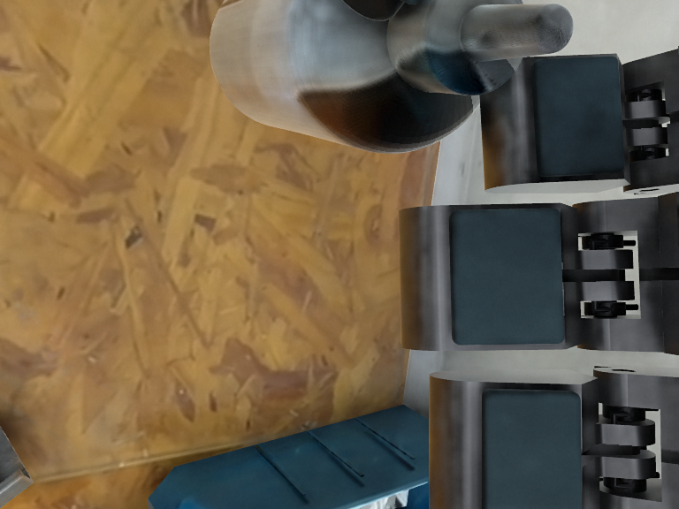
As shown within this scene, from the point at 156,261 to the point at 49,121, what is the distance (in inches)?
3.01

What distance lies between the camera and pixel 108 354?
0.290 m

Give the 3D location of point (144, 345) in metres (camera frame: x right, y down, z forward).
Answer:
(-0.094, 0.044, 0.298)

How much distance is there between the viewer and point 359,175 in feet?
1.138

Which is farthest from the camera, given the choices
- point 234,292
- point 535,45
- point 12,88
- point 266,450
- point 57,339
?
point 266,450

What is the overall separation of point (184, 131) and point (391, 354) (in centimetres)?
19.0

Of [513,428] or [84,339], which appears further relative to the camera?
[84,339]

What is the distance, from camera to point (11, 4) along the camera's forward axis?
239 millimetres

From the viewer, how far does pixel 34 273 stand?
0.264 m

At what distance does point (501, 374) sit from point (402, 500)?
280mm

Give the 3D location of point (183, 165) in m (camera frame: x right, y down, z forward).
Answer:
(-0.073, -0.042, 0.290)

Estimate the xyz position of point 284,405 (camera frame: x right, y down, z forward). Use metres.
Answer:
(-0.031, 0.086, 0.352)

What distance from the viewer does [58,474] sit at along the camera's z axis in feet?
0.947

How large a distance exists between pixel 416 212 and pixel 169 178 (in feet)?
0.677

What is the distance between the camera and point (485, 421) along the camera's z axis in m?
0.099

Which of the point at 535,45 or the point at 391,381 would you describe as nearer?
the point at 535,45

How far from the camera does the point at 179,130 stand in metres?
0.286

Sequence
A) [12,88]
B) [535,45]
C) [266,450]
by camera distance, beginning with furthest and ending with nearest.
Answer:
[266,450]
[12,88]
[535,45]

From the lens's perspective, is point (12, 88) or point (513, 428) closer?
point (513, 428)

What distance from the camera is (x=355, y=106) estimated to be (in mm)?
126

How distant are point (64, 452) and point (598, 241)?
0.874ft

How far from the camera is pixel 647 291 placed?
0.346ft

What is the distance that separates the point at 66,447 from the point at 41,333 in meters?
0.058
